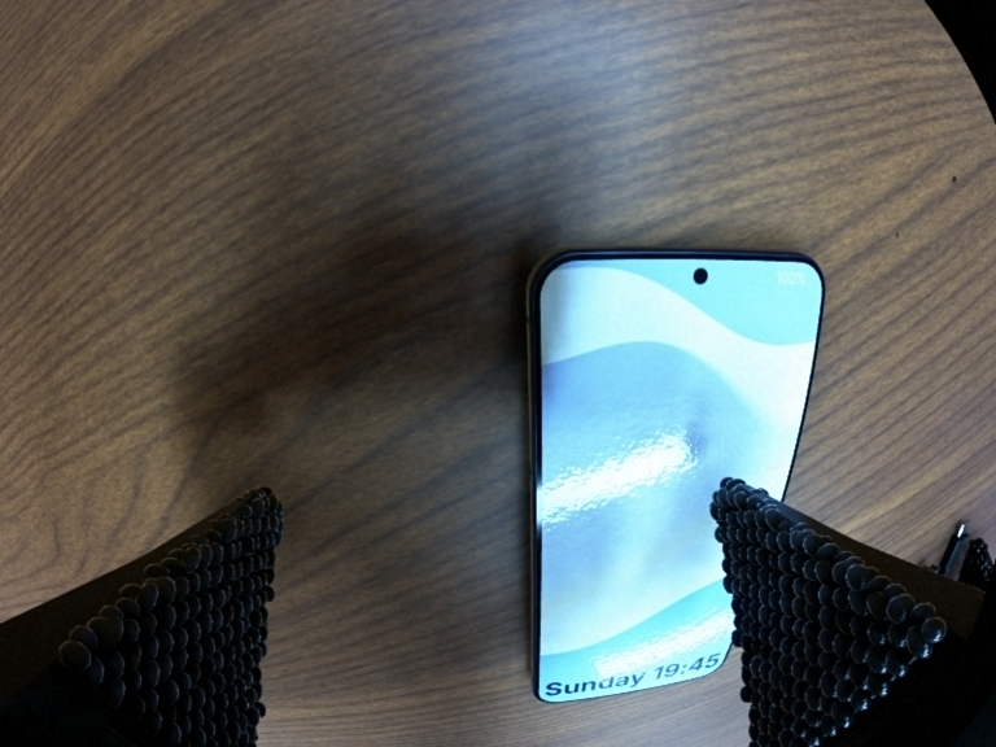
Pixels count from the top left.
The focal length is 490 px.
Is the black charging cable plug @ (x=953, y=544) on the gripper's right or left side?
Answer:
right
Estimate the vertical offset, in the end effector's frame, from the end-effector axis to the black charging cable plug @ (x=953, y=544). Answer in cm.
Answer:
down by 7.1
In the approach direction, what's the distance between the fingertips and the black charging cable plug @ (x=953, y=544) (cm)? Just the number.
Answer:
1.4
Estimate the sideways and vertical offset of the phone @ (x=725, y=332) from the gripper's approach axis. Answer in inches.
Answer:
right by 2.1, then up by 1.3
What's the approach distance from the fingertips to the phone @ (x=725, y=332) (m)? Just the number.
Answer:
0.022
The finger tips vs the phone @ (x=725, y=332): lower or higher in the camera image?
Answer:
lower
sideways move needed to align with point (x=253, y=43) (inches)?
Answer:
left by 2.1
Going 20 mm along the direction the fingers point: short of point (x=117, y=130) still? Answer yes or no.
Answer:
yes
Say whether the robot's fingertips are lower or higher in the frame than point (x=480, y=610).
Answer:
higher
